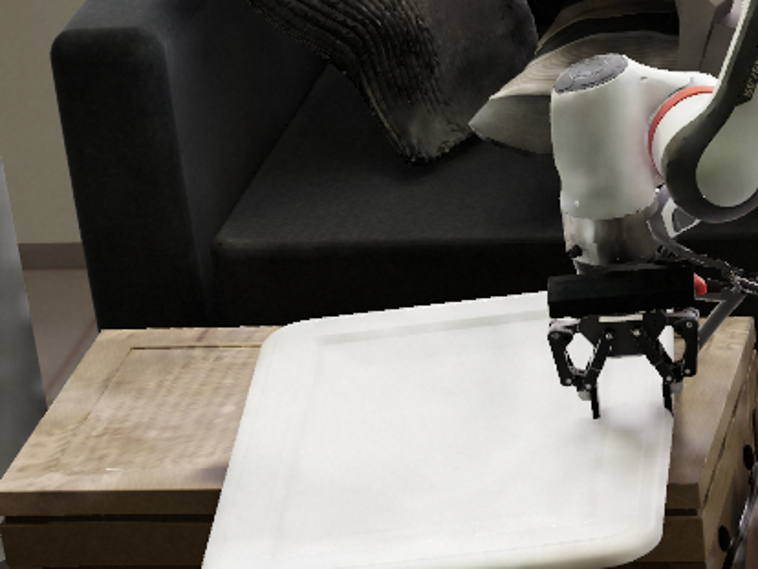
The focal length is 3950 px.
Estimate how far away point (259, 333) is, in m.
4.012
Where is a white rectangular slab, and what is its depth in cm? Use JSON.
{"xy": [467, 436], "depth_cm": 371.9}
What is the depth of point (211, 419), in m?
3.842
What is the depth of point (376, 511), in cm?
359.9
